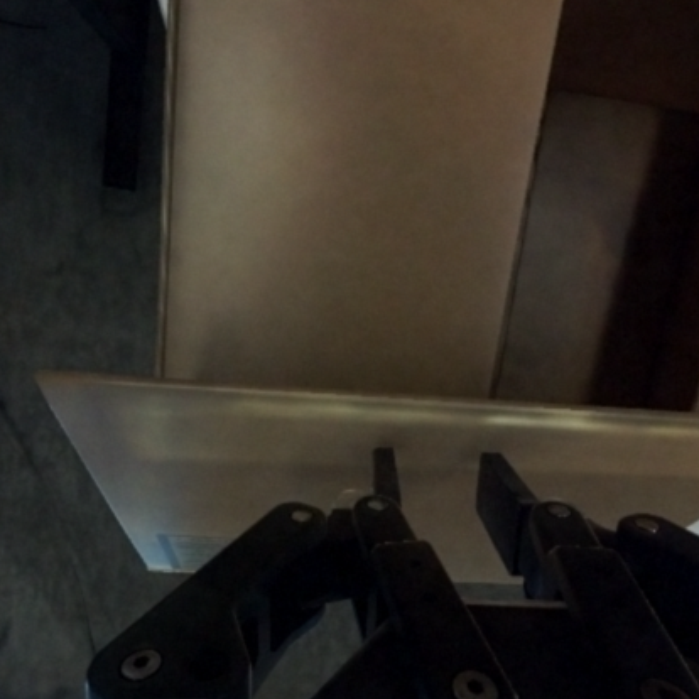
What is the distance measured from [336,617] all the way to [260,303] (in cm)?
137.1

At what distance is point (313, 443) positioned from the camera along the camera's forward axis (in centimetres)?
16.1

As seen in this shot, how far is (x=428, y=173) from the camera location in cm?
24.3

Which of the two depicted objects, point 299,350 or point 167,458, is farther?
point 299,350

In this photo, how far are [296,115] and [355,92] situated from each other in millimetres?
29

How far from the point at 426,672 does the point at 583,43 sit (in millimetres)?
459

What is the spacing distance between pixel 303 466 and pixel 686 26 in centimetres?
40.2

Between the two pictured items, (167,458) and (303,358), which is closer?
(167,458)

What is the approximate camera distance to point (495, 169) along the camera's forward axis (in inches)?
9.65

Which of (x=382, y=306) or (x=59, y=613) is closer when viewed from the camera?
(x=382, y=306)

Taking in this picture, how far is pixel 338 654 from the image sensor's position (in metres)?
1.391

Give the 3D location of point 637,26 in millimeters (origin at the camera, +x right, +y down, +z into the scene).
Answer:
(201, -224, 359)

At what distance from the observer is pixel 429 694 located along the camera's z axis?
0.209ft

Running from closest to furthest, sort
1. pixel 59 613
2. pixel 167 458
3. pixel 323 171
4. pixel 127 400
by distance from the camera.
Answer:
pixel 127 400, pixel 167 458, pixel 323 171, pixel 59 613

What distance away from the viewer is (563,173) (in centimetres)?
49.8

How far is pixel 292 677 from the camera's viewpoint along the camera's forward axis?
1.390 metres

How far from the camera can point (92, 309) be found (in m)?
1.180

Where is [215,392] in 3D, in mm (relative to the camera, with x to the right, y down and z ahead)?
(-38, 12, 139)

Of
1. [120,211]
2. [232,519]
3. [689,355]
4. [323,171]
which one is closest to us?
[232,519]

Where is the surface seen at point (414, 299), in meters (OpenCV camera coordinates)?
(0.033, -0.024, 0.252)

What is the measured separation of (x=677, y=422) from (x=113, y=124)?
1.190m

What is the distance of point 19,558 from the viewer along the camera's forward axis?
1.261m

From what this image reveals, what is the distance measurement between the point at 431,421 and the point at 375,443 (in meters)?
0.021
